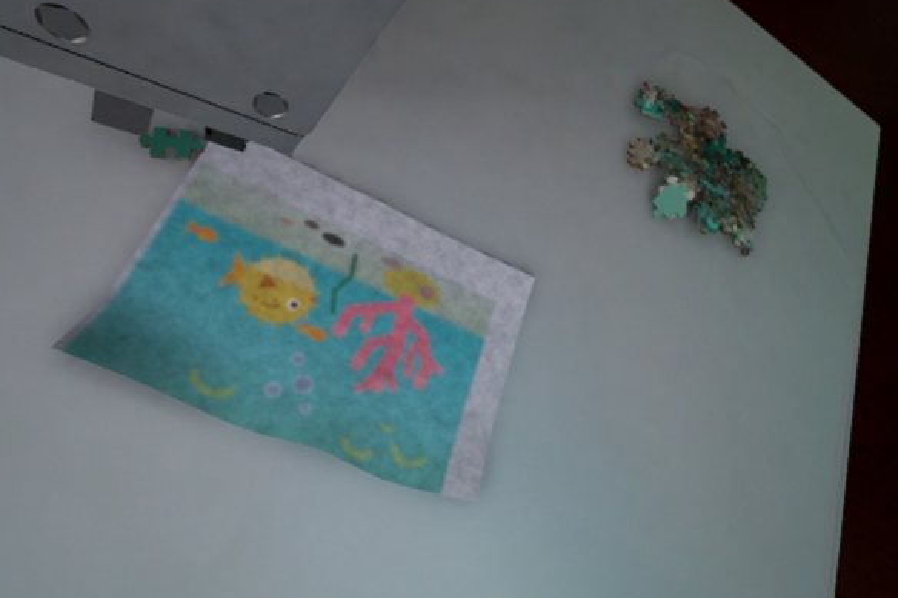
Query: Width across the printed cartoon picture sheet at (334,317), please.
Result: 14.3 cm
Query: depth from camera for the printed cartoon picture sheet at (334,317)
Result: 17.5 cm
